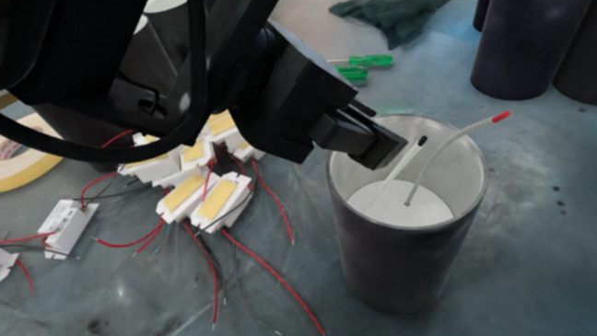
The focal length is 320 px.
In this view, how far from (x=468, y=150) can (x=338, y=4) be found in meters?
0.661

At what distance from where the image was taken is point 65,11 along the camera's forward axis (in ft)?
0.343

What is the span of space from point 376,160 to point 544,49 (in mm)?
347

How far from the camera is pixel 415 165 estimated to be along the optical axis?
0.289 m

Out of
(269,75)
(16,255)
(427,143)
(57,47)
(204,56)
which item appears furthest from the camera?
(16,255)

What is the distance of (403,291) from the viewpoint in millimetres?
263

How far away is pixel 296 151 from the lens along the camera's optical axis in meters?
0.179

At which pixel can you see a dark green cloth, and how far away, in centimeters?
[369,10], 67.5 centimeters

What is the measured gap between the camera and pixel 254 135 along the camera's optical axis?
16.4 centimetres

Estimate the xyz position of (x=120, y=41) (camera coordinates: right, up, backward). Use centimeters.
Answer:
(-8.0, 5.6, -13.7)

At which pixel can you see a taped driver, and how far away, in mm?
(191, 191), 423 mm

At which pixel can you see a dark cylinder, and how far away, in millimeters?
(528,3), 373 millimeters

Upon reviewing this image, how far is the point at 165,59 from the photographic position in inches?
20.68

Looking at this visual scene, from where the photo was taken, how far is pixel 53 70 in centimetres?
11.6

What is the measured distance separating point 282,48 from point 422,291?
0.223 meters

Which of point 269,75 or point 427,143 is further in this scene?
point 427,143

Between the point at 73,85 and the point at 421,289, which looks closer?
the point at 73,85

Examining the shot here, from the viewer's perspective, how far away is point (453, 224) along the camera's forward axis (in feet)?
0.622

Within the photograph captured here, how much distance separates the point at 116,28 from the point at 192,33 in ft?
0.103

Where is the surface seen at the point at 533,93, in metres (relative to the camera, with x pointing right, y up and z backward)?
(0.332, 0.106, -0.457)
